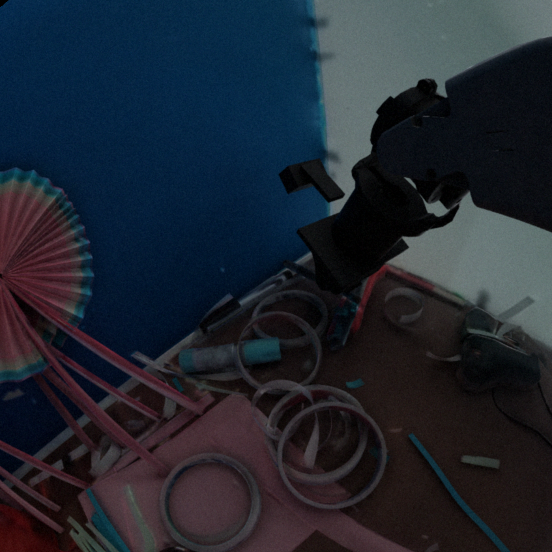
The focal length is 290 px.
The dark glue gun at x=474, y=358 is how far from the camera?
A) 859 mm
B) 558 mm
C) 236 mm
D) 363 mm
C
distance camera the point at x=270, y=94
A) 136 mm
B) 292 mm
B
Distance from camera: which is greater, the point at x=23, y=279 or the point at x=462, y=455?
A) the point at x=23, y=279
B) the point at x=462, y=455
B
